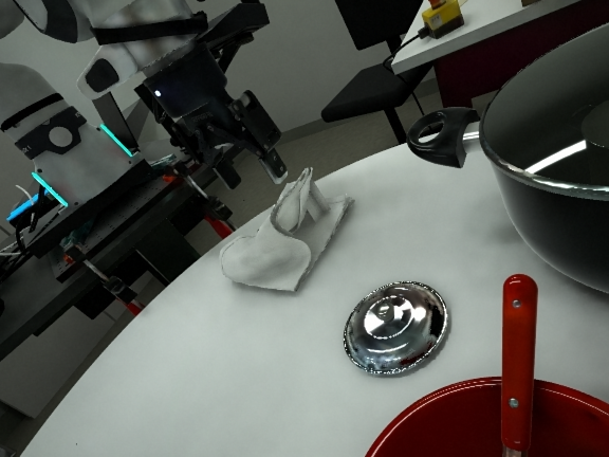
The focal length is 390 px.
[INFO] camera depth of the red utensil handle near (521, 406): 19 cm
[INFO] the stop button near (445, 19) camera distance: 89 cm
[INFO] nearer the camera, the white towel near (296, 244) or the swivel chair near (356, 98): the white towel
